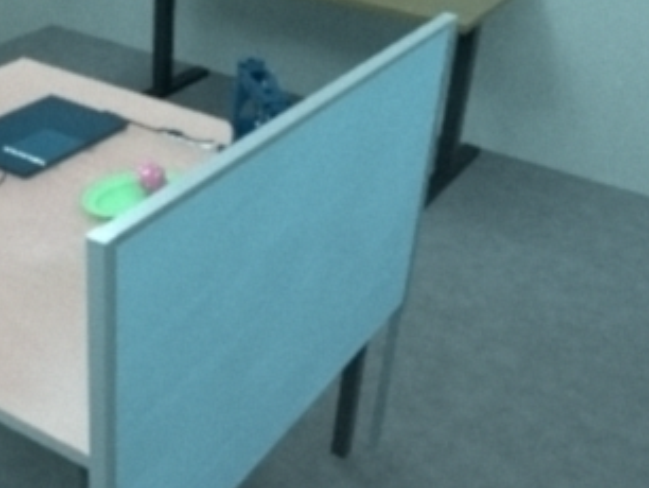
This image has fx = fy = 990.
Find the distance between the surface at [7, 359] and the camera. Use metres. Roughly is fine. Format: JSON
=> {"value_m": 1.4}
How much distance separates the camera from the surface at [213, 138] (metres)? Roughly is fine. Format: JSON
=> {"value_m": 2.2}
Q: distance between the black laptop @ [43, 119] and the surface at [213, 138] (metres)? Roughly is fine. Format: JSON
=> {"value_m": 0.4}
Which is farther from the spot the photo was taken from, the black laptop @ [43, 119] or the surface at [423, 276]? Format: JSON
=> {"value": "surface at [423, 276]"}
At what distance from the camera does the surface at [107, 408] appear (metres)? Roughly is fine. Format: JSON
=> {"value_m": 1.2}
